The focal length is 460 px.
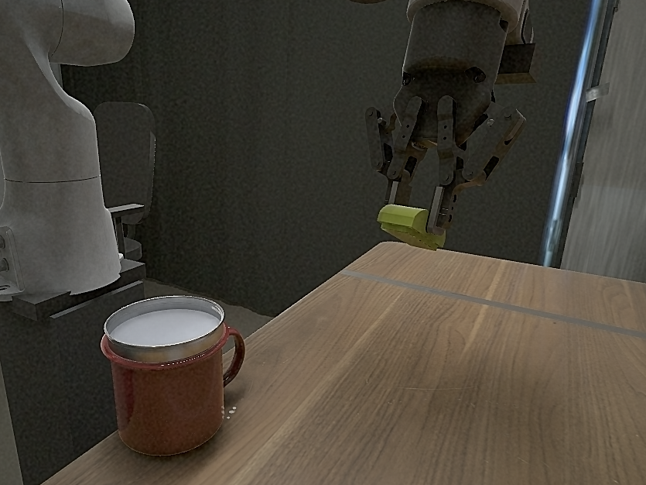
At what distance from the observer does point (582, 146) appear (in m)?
1.713

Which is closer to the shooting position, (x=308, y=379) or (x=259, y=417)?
(x=259, y=417)

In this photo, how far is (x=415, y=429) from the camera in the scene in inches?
14.69

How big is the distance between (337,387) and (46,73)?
460 mm

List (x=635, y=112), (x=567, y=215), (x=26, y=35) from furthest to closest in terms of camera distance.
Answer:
(x=567, y=215)
(x=635, y=112)
(x=26, y=35)

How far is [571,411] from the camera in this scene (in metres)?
0.410

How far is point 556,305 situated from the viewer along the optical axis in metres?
0.634

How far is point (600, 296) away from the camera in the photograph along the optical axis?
0.675 meters

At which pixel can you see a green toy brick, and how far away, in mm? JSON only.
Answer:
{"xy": [396, 217], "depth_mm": 364}

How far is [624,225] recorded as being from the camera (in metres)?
1.723

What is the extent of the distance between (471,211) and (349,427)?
1.663 metres

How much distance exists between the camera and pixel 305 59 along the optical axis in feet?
6.809

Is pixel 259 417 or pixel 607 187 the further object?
pixel 607 187

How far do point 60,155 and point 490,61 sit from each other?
47.1 centimetres

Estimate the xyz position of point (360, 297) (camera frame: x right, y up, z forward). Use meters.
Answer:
(0.050, -0.075, 0.630)

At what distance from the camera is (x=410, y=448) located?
1.153 feet

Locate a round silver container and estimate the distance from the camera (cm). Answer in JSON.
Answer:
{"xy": [160, 318], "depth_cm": 36.2}

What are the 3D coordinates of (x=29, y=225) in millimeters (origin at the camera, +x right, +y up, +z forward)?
(-353, 20, 529)

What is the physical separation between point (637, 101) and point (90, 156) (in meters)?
1.767

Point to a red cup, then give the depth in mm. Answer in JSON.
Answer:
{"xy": [193, 411], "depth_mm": 324}
